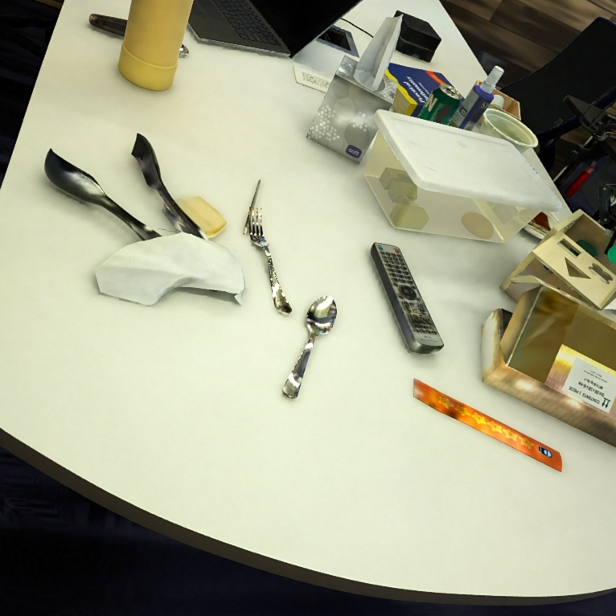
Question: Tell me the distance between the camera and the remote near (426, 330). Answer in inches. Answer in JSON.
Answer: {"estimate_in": 31.7}

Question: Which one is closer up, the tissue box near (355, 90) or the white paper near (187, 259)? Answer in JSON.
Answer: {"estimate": "white paper"}

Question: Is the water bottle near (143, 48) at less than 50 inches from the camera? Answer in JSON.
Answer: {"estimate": true}

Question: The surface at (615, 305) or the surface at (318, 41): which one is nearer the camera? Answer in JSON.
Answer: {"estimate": "surface at (615, 305)"}

